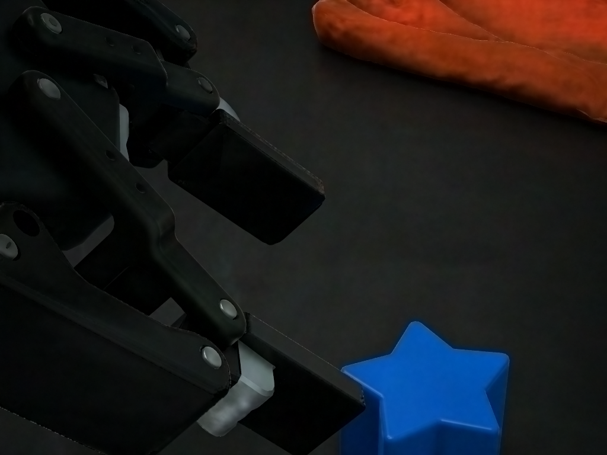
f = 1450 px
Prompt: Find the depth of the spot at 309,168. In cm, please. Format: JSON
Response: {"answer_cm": 50.8}

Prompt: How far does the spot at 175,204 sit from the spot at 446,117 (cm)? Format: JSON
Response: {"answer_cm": 10.8}

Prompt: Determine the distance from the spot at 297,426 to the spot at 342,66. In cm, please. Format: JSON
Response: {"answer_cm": 26.3}

